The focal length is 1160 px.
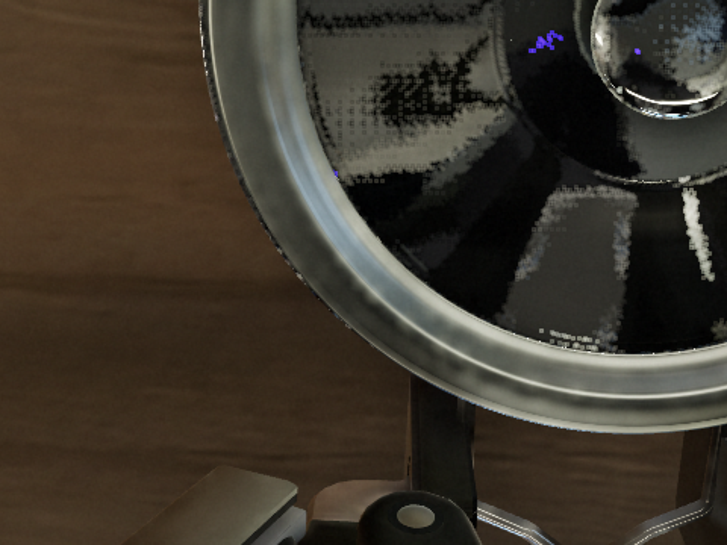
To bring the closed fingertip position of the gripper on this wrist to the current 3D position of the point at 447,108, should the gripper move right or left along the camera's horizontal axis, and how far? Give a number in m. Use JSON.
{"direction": "left", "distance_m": 0.020}

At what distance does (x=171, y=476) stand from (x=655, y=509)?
0.295ft

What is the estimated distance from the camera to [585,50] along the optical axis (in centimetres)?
12.5

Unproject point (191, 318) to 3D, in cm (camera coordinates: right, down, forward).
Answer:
(-3.0, 0.8, 20.5)

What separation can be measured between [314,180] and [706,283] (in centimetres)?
4.8

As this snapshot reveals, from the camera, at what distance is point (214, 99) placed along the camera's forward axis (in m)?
0.130

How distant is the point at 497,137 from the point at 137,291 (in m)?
0.094

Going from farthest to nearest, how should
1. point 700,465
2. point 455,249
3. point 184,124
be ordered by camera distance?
point 184,124
point 700,465
point 455,249

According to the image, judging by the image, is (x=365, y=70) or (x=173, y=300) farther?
(x=173, y=300)

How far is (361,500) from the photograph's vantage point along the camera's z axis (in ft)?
0.446

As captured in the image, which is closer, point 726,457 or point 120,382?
point 726,457

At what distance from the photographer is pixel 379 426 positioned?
211mm

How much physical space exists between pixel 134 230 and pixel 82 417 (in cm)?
3.7

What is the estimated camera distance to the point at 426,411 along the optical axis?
0.152 metres

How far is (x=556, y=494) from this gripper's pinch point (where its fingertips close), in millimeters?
49

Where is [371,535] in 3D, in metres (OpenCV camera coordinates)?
(0.001, 0.027, 0.119)

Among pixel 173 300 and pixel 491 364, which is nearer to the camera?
pixel 491 364

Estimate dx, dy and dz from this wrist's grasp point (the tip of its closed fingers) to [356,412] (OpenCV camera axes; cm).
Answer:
(-3.1, 0.1, 4.1)

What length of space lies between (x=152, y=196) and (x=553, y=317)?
0.281ft

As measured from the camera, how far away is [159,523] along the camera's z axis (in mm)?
111

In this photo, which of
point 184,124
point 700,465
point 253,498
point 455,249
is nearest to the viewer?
point 253,498

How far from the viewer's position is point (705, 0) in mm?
115

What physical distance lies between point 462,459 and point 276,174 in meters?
0.041

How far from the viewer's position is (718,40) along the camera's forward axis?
116mm

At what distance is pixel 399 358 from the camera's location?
13.8 cm

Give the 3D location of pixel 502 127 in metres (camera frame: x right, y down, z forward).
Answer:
(0.015, -0.016, 0.129)

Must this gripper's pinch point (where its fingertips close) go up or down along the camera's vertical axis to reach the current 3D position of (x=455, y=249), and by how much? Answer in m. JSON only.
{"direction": "up", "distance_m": 0.027}
